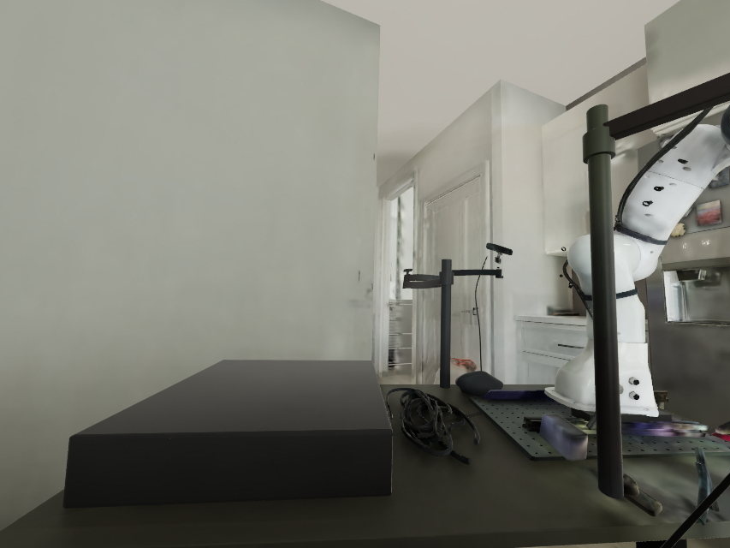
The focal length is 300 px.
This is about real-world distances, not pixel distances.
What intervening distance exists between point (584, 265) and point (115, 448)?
0.875m

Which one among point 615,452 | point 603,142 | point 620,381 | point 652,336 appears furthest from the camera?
point 652,336

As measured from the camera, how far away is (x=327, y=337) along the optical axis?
1633mm

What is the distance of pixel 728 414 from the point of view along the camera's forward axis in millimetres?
1020

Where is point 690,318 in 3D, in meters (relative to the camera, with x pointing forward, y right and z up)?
(1.199, 1.392, -0.194)

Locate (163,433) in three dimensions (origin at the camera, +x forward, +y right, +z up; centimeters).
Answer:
(41.9, -26.4, -21.2)

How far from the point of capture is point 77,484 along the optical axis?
1.340ft

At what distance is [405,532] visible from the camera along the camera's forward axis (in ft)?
1.166

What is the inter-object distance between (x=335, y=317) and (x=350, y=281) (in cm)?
21.3

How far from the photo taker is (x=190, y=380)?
662mm

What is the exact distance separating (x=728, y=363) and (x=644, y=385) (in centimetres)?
86.6

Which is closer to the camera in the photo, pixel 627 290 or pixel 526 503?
pixel 526 503

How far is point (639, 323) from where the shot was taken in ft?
2.063

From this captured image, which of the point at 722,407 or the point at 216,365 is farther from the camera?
the point at 722,407

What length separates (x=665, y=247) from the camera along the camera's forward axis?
4.063 feet

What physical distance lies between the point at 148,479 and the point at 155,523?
55 millimetres

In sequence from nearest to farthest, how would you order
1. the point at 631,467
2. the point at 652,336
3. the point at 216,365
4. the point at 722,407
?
the point at 631,467, the point at 216,365, the point at 722,407, the point at 652,336

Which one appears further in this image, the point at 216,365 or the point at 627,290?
the point at 216,365

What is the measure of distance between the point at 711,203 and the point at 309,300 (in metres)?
1.776

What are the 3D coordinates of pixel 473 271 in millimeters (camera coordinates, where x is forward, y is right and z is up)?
(1283, 478, 7)

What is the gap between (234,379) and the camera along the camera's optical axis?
26.42 inches

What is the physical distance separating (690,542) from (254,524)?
5.778ft

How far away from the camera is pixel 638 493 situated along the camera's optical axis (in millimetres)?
394
